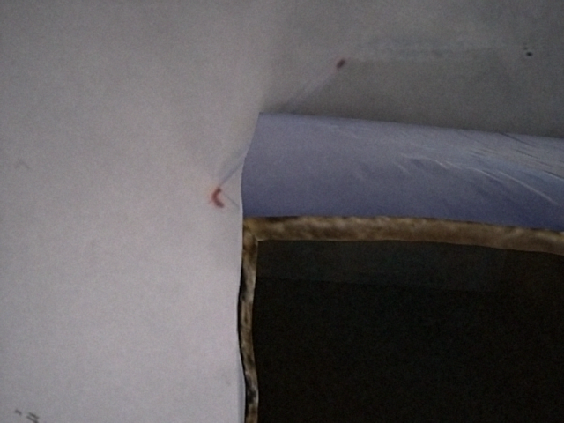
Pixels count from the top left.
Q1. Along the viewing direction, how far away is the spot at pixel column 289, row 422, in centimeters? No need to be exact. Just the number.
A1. 16

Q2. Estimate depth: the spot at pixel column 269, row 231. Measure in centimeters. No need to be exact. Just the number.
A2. 9

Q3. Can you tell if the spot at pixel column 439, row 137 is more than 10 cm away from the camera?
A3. yes

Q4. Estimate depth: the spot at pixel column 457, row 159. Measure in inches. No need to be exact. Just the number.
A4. 6

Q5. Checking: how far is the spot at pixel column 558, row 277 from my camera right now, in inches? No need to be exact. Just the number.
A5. 9

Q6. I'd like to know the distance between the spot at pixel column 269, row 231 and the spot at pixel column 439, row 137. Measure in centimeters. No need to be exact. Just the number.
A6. 15

